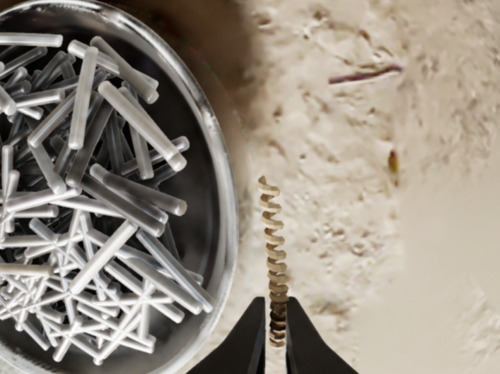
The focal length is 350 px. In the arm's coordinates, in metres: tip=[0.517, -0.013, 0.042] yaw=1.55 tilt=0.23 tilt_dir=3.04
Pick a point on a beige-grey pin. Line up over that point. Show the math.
Beige-grey pin: at (5, 269)
Spot straight below the gripper: (274, 228)
Gap right in the image ≈ -0.171 m
Gap up in the image ≈ -0.020 m
Image right, in the arm's axes = (cos(yaw), sin(yaw)) = (cos(1.55), sin(1.55)) = (0.021, 1.000)
Image up, in the arm's axes = (-sin(yaw), cos(yaw)) = (-1.000, 0.021)
Move = gap right · image right + gap up · image up = -0.171 · (0.021, 1.000) + (-0.020) · (-1.000, 0.021) = (0.016, -0.171) m
Goal = tip + move = (0.517, -0.013) + (0.016, -0.171) = (0.533, -0.184) m
Length of the move = √(0.016² + (-0.171)²) = 0.172 m
Already lined up (within 0.02 m)? 0.172 ≥ 0.02, so no
